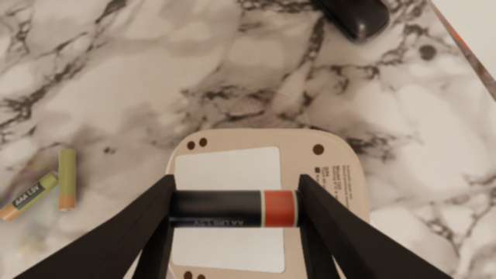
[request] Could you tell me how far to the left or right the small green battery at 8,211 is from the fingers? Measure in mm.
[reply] Looks like 160 millimeters to the left.
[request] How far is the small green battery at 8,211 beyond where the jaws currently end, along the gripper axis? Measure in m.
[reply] About 0.054 meters along the axis.
